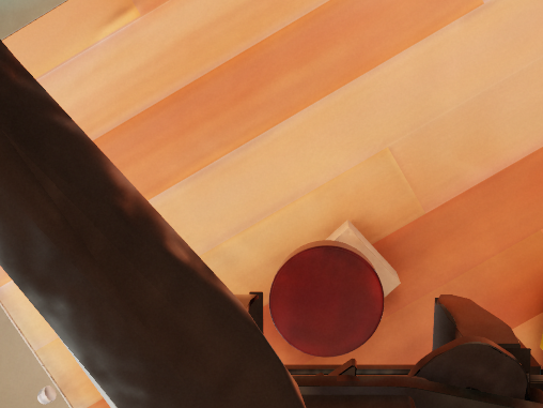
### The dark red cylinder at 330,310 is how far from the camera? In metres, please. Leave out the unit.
0.200

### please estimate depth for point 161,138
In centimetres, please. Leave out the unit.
23.0

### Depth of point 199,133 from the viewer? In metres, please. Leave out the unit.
0.228

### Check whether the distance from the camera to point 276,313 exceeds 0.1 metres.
Yes.

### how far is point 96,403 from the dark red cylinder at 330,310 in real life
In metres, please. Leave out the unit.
0.113

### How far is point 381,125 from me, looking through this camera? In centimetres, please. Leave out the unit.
22.0

